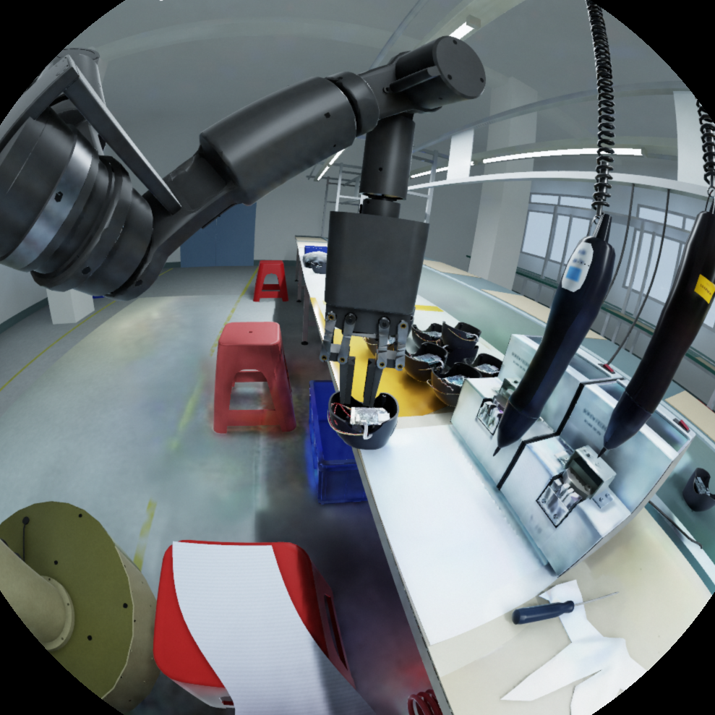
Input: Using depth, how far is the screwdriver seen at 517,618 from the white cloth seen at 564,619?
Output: 6.2 cm.
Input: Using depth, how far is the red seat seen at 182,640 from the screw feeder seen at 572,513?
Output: 56.8 cm.
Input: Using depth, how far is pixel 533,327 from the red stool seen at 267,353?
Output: 114.8 cm.
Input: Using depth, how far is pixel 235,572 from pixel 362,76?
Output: 67.8 cm.
